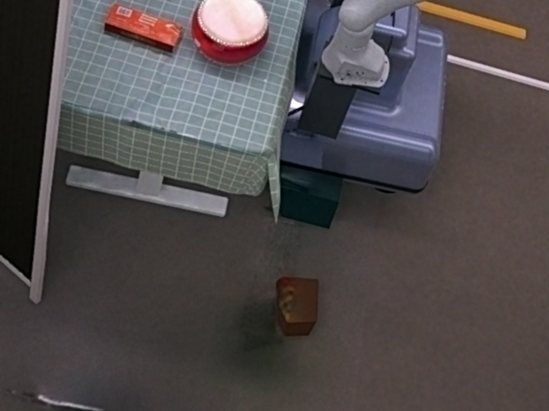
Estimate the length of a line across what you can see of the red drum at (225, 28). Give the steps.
True size ≈ 24.1 cm
Edges: (191, 28), (268, 28)
Size in pixels = 268 − 191 = 77 px
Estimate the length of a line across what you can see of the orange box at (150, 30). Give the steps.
True size ≈ 22.9 cm
Edges: (107, 16), (177, 39)
Size in pixels = √((177 − 107)² + (39 − 16)²) = 74 px
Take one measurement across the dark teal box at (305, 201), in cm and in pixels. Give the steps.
True size ≈ 19.1 cm
Edges: (301, 221), (312, 171)
Size in pixels = √((312 − 301)² + (221 − 171)²) = 51 px
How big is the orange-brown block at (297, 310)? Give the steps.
True size ≈ 19.6 cm
Edges: (297, 277), (297, 335)
Size in pixels = 335 − 277 = 58 px
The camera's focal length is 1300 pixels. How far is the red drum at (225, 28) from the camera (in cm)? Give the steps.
Depth = focal length × true size ÷ size in pixels = 1300 × 24.1 ÷ 77 = 406.9 cm
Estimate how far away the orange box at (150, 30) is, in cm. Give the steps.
Depth = focal length × true size ÷ size in pixels = 1300 × 22.9 ÷ 74 = 402.3 cm
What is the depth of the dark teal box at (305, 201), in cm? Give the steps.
Depth = focal length × true size ÷ size in pixels = 1300 × 19.1 ÷ 51 = 486.9 cm
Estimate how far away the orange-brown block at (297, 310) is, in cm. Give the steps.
Depth = focal length × true size ÷ size in pixels = 1300 × 19.6 ÷ 58 = 439.3 cm
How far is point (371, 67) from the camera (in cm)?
417.4
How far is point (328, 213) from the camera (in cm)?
465.2
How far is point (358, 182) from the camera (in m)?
4.70
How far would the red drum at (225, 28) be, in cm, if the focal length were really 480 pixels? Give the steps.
Depth = focal length × true size ÷ size in pixels = 480 × 24.1 ÷ 77 = 150.2 cm
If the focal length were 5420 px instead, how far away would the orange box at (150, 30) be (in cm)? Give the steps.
Depth = focal length × true size ÷ size in pixels = 5420 × 22.9 ÷ 74 = 1677.3 cm
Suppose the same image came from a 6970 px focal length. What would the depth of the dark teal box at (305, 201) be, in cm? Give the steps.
Depth = focal length × true size ÷ size in pixels = 6970 × 19.1 ÷ 51 = 2610.3 cm
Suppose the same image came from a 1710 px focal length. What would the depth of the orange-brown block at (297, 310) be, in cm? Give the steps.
Depth = focal length × true size ÷ size in pixels = 1710 × 19.6 ÷ 58 = 577.9 cm
